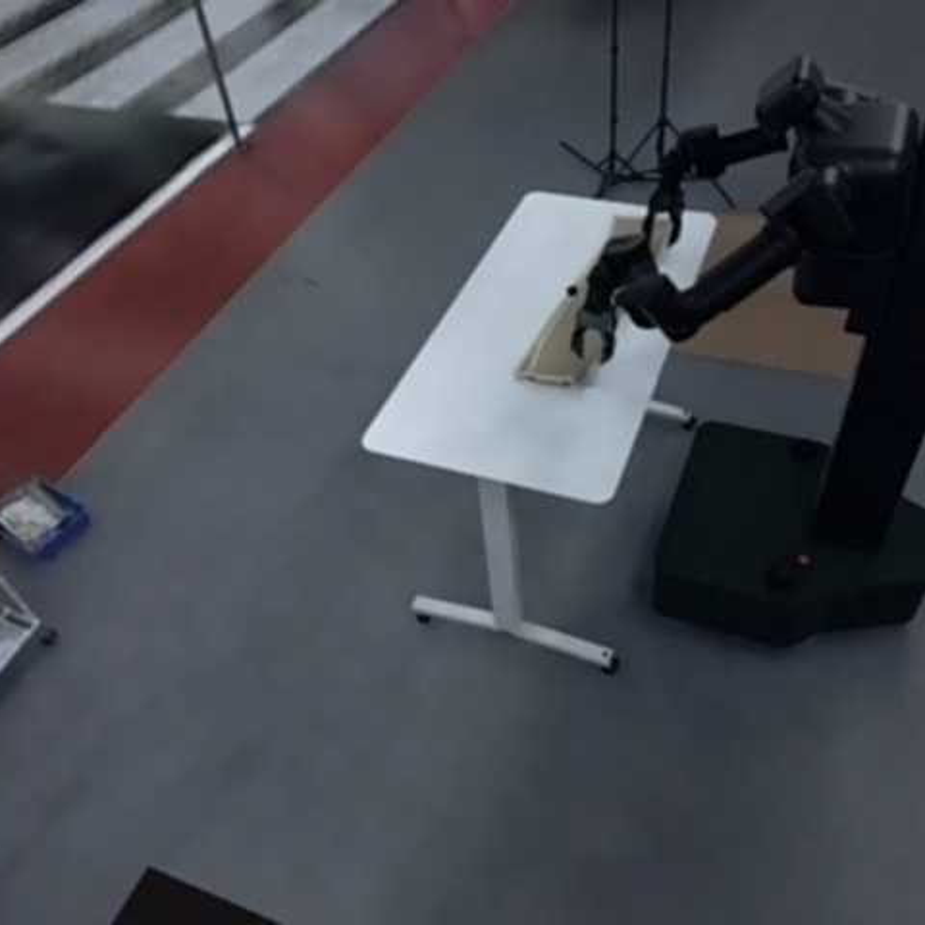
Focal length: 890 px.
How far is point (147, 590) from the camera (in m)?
2.810
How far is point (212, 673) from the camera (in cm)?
258.1
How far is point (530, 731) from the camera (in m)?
2.383
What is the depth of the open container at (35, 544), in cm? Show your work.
Physical size ≈ 18.2 cm
Edges: (9, 531), (47, 489)
Size in pixels = √((47 - 9)² + (531 - 489)²) = 57 px
Distance = focal length × physical size / size in pixels = 890 × 18.2 / 57 = 284.2 cm
